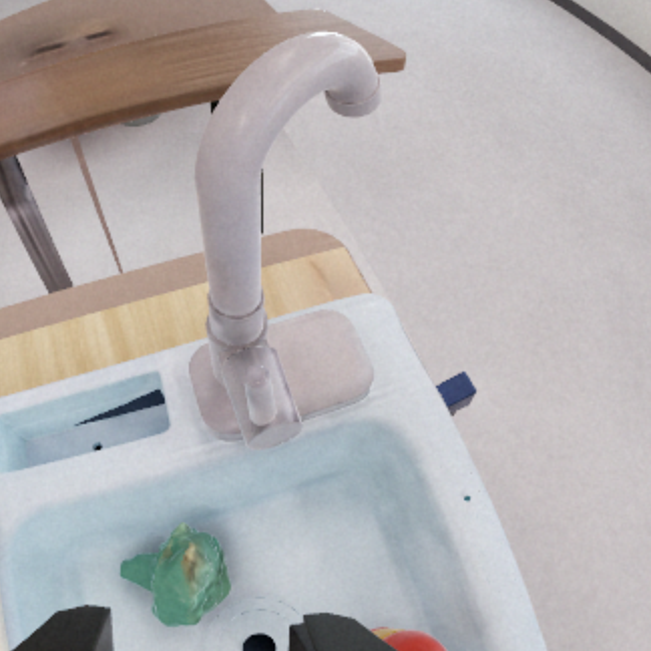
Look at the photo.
How far is the green broccoli toy at [195, 559] to the gray faucet handle at [256, 408] in mm? -> My estimate is 95 millimetres.
Range to the gray faucet spout at [282, 93] in mm? -> The gray faucet spout at [282, 93] sits about 125 millimetres away.
What depth would a depth sensor at the camera report for the spot at pixel [256, 201] in mm? -> 144 millimetres.
